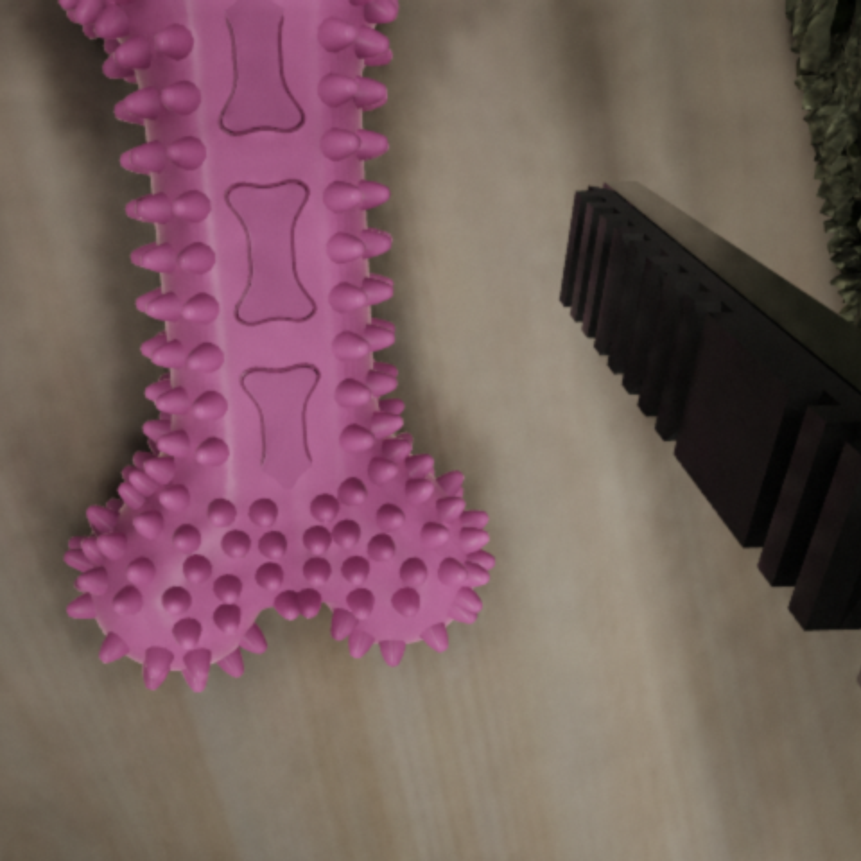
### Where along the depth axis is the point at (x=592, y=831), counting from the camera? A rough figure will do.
17 cm

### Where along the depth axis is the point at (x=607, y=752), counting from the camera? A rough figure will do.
17 cm

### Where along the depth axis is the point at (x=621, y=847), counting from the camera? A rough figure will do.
17 cm

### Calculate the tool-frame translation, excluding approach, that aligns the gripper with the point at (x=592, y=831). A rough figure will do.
right 6 cm and down 12 cm

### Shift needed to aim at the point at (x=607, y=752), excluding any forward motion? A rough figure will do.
right 6 cm and down 10 cm

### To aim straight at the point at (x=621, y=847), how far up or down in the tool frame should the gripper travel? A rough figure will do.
down 12 cm

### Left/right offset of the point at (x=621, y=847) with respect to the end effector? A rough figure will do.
right 6 cm

